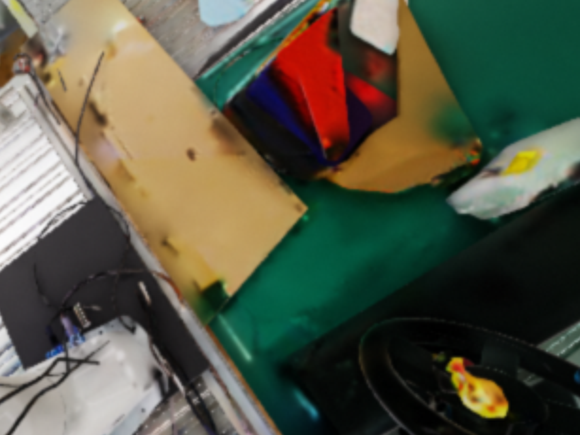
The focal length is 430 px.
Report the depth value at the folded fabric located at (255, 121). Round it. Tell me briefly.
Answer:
It's 80 centimetres away.
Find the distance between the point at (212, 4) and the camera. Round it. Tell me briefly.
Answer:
About 86 centimetres.
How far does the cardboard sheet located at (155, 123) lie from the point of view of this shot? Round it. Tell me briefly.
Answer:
Around 80 centimetres.
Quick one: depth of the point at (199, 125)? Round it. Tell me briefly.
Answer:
I'd estimate 79 centimetres.
